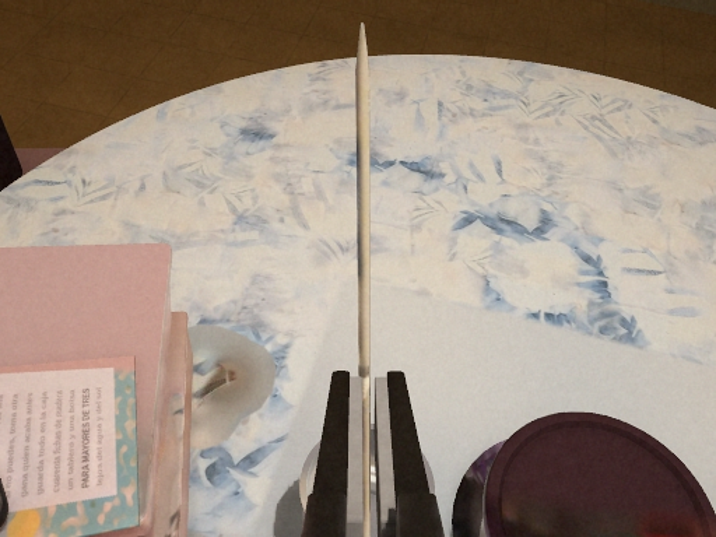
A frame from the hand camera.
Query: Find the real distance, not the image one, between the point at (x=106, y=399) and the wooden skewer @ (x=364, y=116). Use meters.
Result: ~0.332 m
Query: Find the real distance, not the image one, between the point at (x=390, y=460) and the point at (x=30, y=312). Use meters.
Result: ~0.386 m
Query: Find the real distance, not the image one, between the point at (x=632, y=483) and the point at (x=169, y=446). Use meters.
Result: ~0.310 m
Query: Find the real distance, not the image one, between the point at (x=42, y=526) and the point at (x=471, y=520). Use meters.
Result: ~0.292 m
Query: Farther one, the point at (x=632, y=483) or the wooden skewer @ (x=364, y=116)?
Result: the point at (x=632, y=483)
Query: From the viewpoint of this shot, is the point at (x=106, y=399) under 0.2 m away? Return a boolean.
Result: false
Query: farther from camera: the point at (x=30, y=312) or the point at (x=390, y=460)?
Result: the point at (x=30, y=312)
